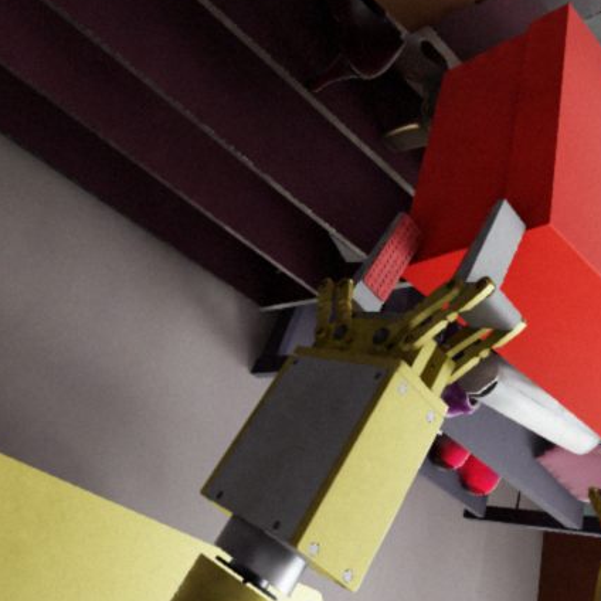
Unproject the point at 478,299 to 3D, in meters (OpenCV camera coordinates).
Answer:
(0.085, -0.001, 0.326)

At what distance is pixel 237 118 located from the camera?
2.678ft

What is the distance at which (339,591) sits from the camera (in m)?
1.286

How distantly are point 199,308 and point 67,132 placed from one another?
348 millimetres

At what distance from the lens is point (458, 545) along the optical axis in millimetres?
1504

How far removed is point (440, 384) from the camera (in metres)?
0.342

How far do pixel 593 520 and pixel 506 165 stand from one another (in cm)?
109.1

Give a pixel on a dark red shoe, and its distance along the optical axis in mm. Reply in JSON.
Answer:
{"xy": [362, 17], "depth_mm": 613}

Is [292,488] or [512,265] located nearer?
[292,488]

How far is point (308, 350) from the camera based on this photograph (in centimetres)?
38.9

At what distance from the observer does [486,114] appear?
0.466 metres

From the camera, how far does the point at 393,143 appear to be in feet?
2.402

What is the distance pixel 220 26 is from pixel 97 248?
1.339 feet

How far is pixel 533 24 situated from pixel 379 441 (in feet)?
1.095

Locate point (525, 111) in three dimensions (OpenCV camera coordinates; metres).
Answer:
(0.147, -0.124, 0.431)

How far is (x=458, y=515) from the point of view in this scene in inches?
59.65

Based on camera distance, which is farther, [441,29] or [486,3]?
[486,3]
